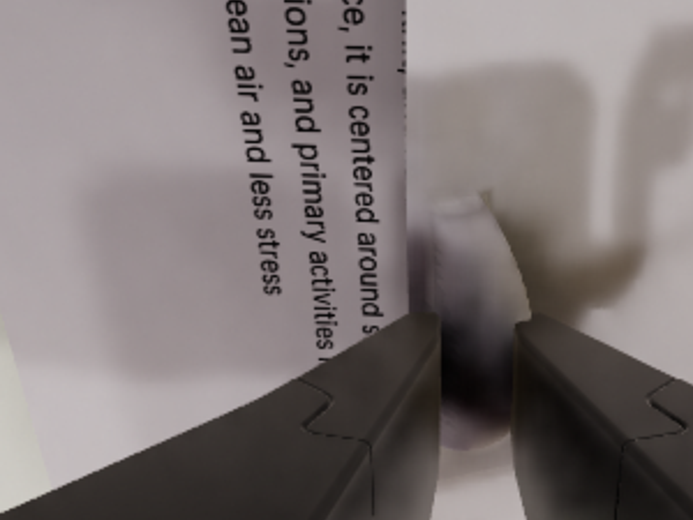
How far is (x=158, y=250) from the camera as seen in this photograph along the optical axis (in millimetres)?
175

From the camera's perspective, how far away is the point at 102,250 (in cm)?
17.7

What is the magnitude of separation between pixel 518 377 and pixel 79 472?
12.2cm

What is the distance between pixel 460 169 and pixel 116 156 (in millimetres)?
67

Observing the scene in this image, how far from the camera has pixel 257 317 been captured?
0.593 ft

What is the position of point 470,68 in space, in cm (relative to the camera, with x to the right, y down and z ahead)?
(1.4, -2.2, 11.8)

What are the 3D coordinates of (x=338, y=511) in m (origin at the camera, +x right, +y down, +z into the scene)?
(0.000, 0.016, 0.064)

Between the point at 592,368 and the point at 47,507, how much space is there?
52 mm

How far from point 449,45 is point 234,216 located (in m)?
0.06

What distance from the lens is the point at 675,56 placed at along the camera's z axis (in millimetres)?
123

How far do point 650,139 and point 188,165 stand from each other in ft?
0.24

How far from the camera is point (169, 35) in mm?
154

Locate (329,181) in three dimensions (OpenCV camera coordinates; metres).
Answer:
(-0.002, -0.012, 0.164)

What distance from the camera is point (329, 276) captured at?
17.4cm

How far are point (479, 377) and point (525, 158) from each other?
2.8 centimetres

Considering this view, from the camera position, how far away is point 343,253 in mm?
171

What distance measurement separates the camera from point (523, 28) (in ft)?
0.39

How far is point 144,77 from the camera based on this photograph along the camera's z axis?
0.519ft
